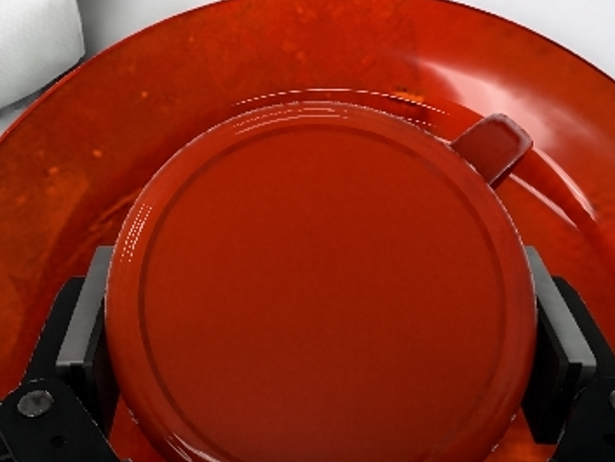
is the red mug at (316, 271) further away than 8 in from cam no
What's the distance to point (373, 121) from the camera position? ~0.137 m
